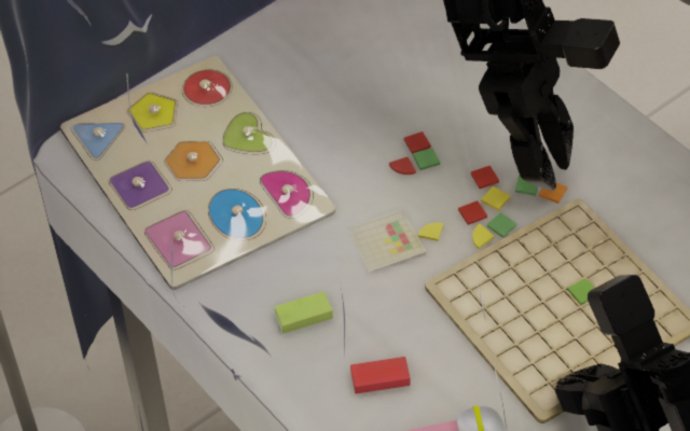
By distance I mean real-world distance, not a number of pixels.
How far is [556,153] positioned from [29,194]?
1.284 metres

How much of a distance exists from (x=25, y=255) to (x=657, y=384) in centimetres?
156.0

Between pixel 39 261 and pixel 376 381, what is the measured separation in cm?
120.5

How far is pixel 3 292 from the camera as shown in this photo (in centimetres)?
281.8

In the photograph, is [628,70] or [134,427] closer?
[134,427]

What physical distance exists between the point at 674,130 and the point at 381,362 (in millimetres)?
1354

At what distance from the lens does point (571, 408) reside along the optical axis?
1721 mm

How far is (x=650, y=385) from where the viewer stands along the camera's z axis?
160.7 centimetres

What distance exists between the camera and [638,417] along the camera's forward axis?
5.271 ft

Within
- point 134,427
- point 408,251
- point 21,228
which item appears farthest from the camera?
point 21,228

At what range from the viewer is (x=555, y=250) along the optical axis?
6.250 feet

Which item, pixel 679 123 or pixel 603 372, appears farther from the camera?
pixel 679 123

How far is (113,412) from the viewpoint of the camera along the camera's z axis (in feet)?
8.743

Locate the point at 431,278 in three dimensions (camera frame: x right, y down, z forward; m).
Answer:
(0.096, 0.070, 1.881)

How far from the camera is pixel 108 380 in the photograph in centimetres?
270.2

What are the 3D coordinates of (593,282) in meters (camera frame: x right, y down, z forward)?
(0.274, 0.074, 1.875)

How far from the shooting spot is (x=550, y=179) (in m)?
1.906
